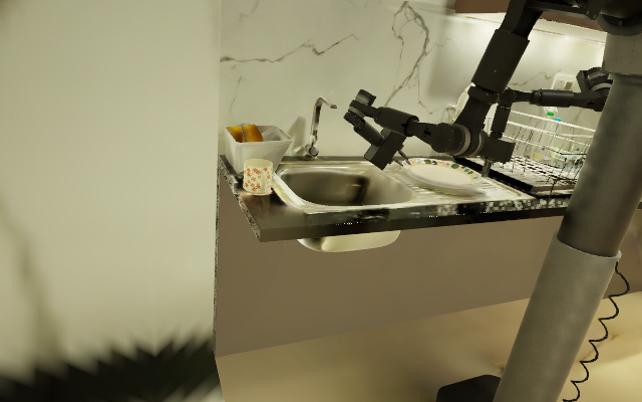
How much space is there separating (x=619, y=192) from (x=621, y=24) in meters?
0.424

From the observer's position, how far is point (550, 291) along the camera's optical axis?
1.220 meters

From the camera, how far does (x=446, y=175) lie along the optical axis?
4.972 feet

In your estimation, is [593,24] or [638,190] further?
[593,24]

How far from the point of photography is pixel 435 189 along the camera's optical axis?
1384 mm

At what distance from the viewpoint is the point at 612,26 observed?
3.087ft

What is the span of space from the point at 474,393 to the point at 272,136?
1.322m

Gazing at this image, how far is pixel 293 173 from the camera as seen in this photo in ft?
4.697

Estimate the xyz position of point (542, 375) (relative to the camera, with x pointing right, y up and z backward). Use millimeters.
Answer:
(713, -561, -1284)

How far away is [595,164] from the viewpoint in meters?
1.092

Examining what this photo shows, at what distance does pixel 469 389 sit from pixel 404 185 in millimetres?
941

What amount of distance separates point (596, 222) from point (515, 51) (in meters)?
0.555

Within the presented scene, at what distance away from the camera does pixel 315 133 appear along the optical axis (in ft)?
4.902

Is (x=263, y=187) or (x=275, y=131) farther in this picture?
(x=275, y=131)

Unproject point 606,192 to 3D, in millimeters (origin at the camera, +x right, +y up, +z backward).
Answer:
(772, 23, -1077)

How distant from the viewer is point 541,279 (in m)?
1.258

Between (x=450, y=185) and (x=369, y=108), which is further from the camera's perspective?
(x=450, y=185)
